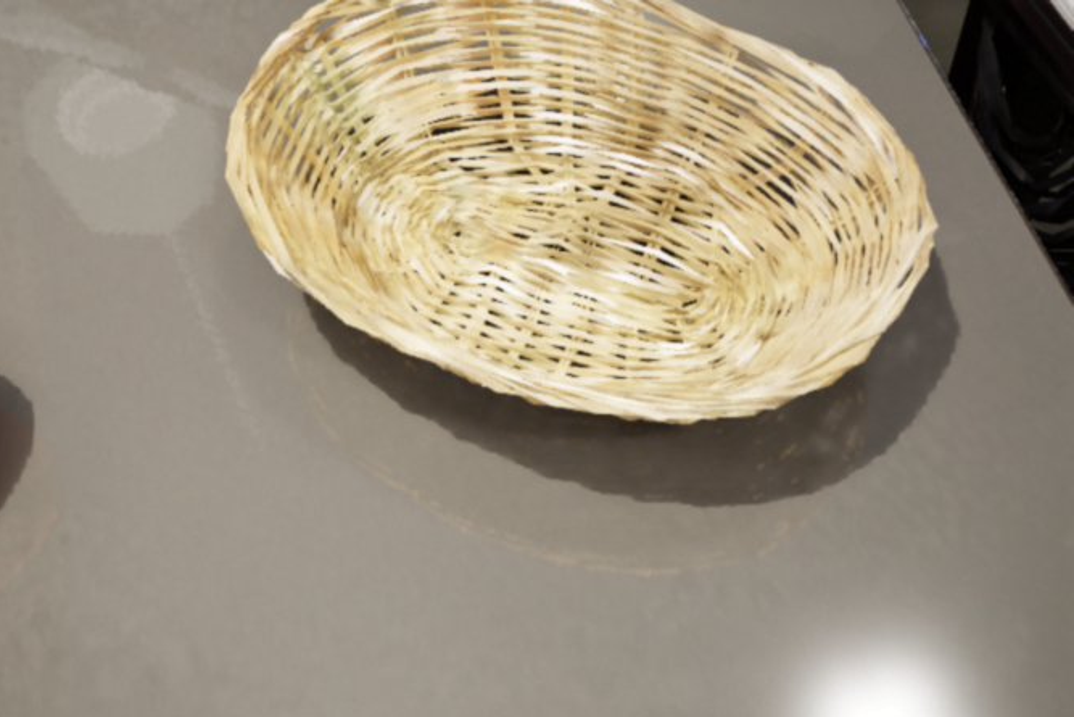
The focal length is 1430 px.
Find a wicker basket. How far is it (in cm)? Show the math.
Pixel: (830, 300)
Opposite edges: (241, 211), (931, 211)
Span in the image = 931 - 241 = 690 px
Physical span ≈ 21.1 cm
Distance = focal length × physical span / span in the image = 1430 × 21.1 / 690 = 43.7 cm
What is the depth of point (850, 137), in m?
0.459
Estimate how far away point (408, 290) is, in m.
0.494
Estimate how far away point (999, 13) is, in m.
0.690
